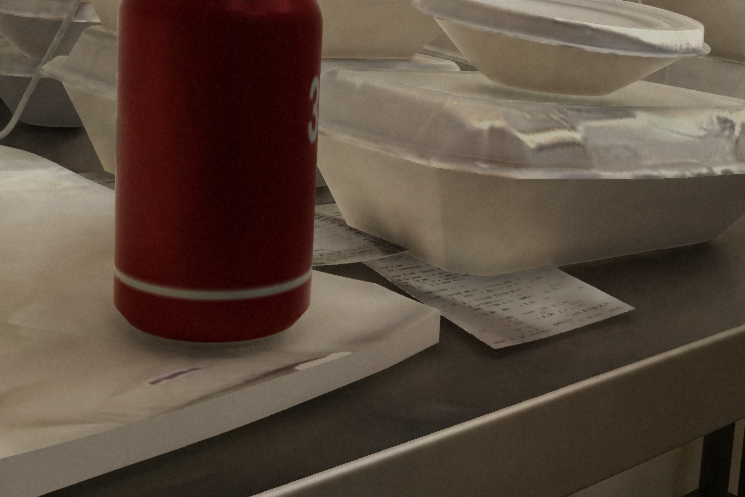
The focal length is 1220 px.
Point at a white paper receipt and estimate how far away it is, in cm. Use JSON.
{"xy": [530, 291], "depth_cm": 49.3}
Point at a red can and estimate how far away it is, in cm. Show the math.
Location: (239, 197)
Opposite edges: (114, 151), (317, 155)
Span in the image = sqrt((317 - 114)^2 + (155 - 151)^2) = 203 px
Real span: about 6.4 cm
Distance from the camera = focal length * real span / span in the image = 1220 * 6.4 / 203 = 38.5 cm
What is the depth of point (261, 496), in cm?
31.9
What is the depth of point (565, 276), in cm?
51.3
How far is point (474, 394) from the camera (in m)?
0.393
